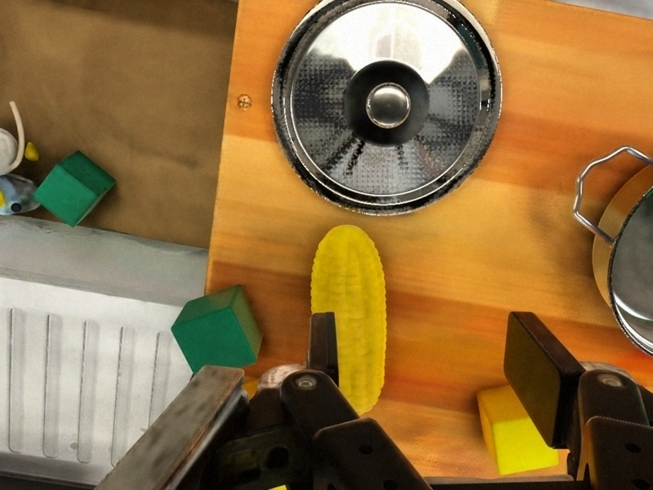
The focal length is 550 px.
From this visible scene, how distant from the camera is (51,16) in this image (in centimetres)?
31.3

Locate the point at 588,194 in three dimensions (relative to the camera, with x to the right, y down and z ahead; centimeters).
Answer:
(12.0, -2.3, 24.9)

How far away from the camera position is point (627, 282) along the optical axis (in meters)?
0.261

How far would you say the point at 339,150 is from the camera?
0.242m

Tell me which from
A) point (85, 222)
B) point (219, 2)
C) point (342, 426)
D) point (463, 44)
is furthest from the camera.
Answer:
point (85, 222)

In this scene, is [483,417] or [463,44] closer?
[463,44]

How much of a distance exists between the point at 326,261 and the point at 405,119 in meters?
0.070

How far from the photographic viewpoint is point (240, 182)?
0.249m

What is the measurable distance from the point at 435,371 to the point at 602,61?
6.35 inches

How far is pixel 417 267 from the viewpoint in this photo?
0.856ft

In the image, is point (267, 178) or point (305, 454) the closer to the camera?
point (305, 454)

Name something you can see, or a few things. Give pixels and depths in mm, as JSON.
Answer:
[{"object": "green cube", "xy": [85, 187], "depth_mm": 324}, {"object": "steel pot lid", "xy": [382, 74], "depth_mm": 230}]

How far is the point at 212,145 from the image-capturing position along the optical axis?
33.7 centimetres

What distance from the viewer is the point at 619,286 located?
0.262m

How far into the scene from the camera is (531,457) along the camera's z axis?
0.850ft

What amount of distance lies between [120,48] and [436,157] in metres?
0.199

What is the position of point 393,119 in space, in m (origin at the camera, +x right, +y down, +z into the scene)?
(0.028, -0.052, 0.226)

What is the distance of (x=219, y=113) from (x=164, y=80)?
3.7 centimetres
